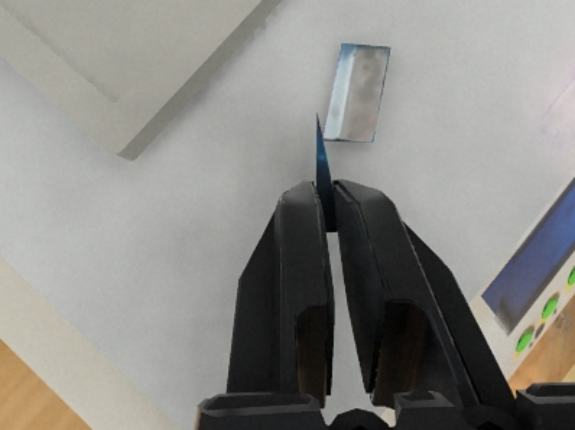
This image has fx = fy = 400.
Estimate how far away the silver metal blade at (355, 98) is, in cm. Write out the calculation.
True size ~ 3.7 cm
Edges: (348, 141), (366, 45)
Size in the image = sqrt((366 - 348)**2 + (141 - 45)**2) = 98 px
Depth = focal length * true size / size in the image = 400 * 3.7 / 98 = 15.1 cm
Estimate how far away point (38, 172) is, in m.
0.147
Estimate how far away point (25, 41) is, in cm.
13.0
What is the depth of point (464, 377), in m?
0.049
